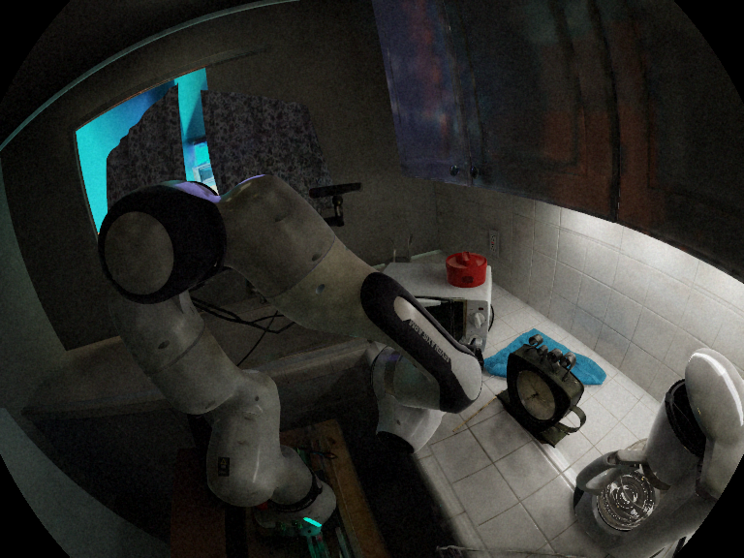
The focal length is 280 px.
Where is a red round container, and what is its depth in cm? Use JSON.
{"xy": [455, 264], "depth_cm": 77.3}
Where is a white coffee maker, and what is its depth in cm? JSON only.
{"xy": [584, 511], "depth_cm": 28.0}
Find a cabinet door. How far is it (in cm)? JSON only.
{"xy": [526, 99], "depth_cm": 37.3}
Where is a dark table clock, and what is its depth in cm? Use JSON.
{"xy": [548, 383], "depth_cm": 44.3}
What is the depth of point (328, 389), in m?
0.94
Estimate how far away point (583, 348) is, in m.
0.69
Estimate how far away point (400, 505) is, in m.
1.11
